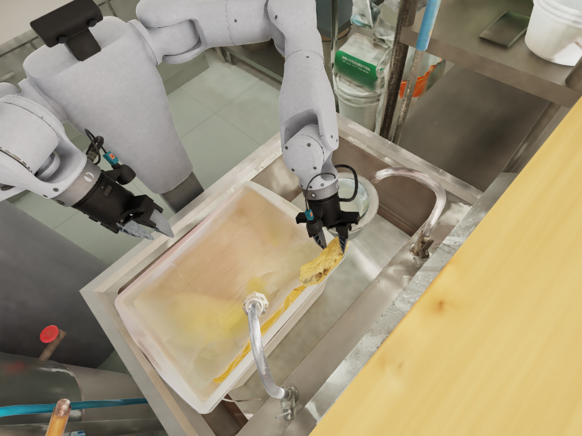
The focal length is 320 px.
**Question:** I'd like the distance from the camera to the pole at [418, 59].
**Answer:** 0.842 m

**Question:** Answer this for the image: point [1, 309] closer to the camera than the dark rectangular slab at [504, 32]?
**Answer:** No

**Question:** Of point [89, 274] and point [375, 314], which is a longer way from the camera?
**Answer:** Point [89, 274]

**Question:** Under 2 m from the camera, point [11, 302]?
**Answer:** Yes

